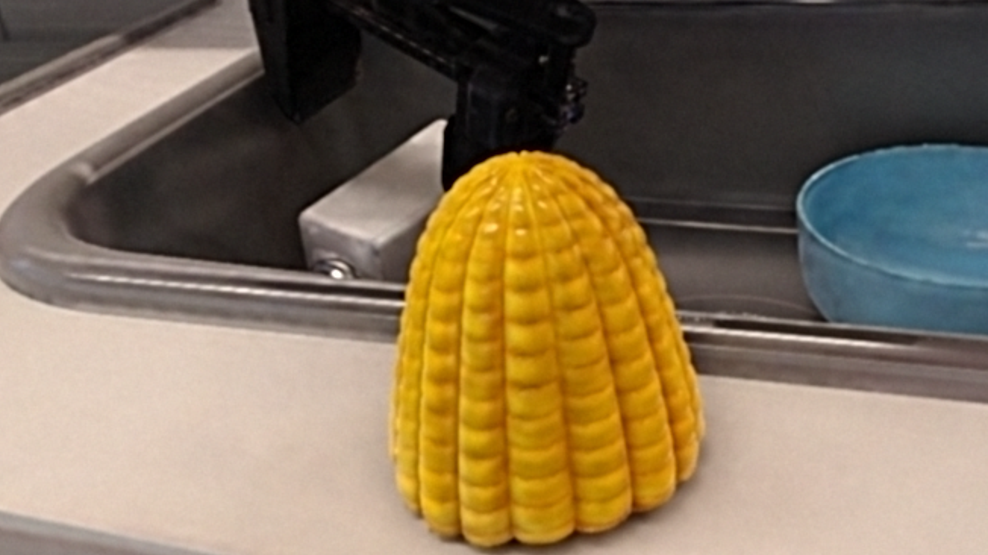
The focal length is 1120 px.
What would you say the width of the yellow corn is (mm)? Number only.
Answer:
35
What's the depth to the yellow corn (mm)? Number only.
Answer:
123
